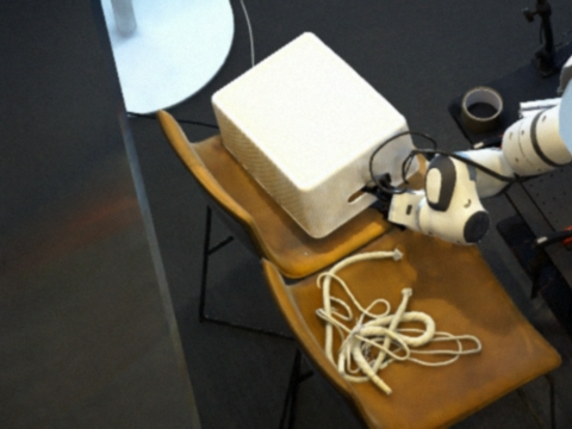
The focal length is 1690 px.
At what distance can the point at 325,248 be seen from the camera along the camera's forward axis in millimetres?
3604

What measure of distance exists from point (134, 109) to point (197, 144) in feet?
3.238

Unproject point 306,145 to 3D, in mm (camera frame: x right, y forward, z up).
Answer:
(43, 3509, 142)

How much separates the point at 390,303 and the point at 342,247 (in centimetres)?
15.9

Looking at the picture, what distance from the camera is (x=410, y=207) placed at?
3.385m

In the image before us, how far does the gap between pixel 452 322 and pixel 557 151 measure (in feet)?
1.972

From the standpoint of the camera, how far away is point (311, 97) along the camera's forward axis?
3586 millimetres

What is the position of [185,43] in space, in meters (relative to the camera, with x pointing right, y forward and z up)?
(-0.284, 4.787, 0.483)

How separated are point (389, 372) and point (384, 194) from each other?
366 millimetres

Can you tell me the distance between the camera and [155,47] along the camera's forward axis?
15.702ft

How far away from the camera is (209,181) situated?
3.407 m

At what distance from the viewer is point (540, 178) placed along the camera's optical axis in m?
3.607

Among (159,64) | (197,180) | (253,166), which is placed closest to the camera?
(197,180)

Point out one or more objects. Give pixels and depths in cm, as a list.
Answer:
- white basket (321, 100): 357.5 cm
- brown chair (467, 300): 355.3 cm
- thick white rope (418, 341): 349.2 cm
- braided white rope (379, 254): 357.7 cm

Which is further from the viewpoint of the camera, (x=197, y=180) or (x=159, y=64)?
(x=159, y=64)

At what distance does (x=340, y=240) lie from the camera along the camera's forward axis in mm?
3611

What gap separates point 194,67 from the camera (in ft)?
15.561
